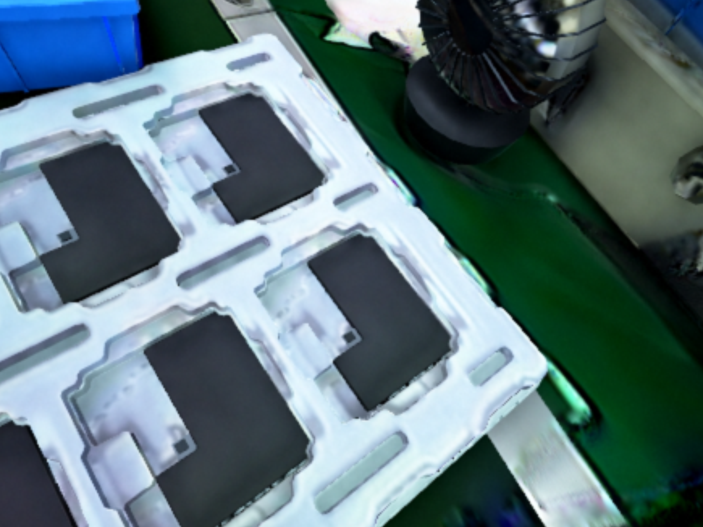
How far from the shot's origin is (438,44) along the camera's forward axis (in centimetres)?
26.1

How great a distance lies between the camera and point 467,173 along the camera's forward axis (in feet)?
1.035

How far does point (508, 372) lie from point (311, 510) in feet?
0.378

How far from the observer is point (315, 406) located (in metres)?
0.207

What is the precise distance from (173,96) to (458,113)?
0.176m

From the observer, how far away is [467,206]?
0.302 meters

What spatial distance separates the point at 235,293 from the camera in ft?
0.737

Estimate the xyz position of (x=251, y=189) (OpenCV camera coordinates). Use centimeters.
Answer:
(-5.7, -4.2, 26.2)

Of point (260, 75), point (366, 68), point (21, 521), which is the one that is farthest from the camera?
point (366, 68)

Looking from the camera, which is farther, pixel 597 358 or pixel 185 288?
pixel 597 358

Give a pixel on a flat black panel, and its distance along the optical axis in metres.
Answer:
(117,241), 0.234 metres

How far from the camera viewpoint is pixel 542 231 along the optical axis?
304 mm

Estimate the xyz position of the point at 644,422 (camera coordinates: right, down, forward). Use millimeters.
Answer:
(165, 90, 253)

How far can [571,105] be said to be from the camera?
311 mm

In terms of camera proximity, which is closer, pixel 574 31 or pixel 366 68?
pixel 574 31

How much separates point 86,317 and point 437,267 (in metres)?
0.173

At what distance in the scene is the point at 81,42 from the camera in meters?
0.263

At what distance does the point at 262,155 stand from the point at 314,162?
0.031 meters
